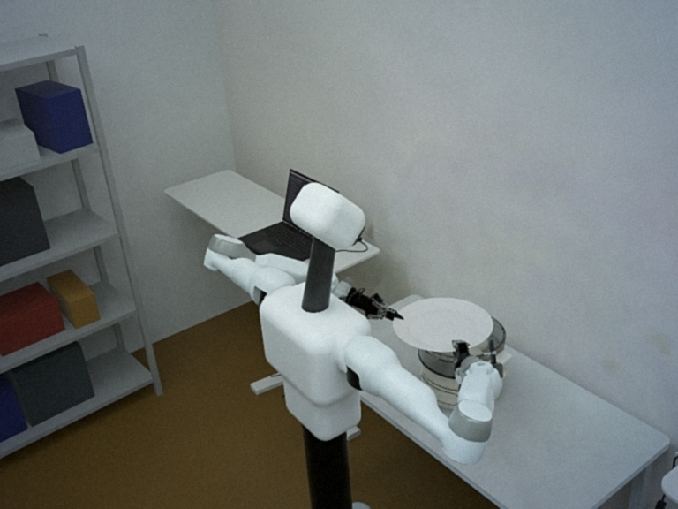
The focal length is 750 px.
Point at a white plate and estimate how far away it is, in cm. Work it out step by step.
Location: (433, 328)
Edge pixels: (393, 324), (493, 324)
Span in the image = 493 - 393 = 100 px
Real span ≈ 31.7 cm
Depth = focal length × real span / span in the image = 750 × 31.7 / 100 = 237.8 cm
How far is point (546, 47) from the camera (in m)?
2.265
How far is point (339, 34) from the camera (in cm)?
306.3
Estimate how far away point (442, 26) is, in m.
2.581
